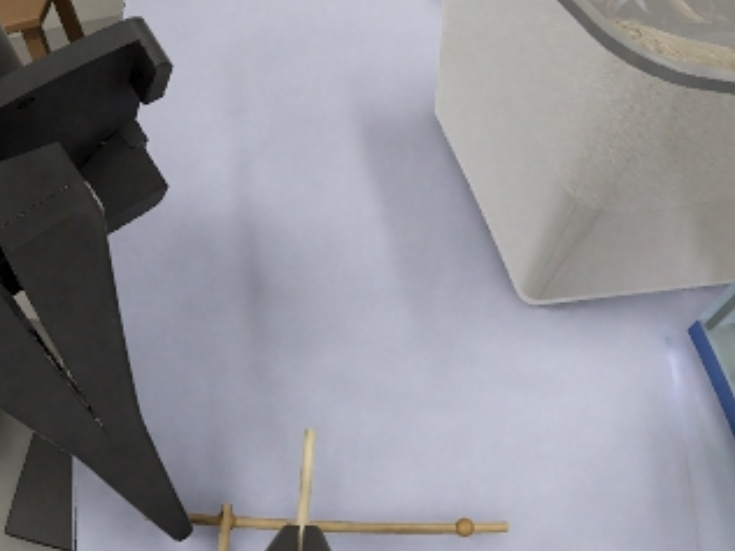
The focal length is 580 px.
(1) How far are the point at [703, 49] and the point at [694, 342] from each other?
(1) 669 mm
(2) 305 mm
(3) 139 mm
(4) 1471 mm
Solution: (3) 139 mm
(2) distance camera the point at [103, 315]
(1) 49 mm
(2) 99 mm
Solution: (2) 99 mm
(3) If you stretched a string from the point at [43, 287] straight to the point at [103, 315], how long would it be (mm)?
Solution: 13 mm
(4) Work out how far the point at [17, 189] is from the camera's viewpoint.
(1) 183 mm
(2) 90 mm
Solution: (2) 90 mm
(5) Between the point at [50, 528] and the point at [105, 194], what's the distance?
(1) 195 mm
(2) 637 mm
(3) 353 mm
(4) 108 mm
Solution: (2) 637 mm
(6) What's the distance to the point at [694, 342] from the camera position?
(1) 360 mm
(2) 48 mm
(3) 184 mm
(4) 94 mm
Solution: (3) 184 mm
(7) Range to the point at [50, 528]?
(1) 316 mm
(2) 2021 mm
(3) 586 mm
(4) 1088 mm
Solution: (3) 586 mm
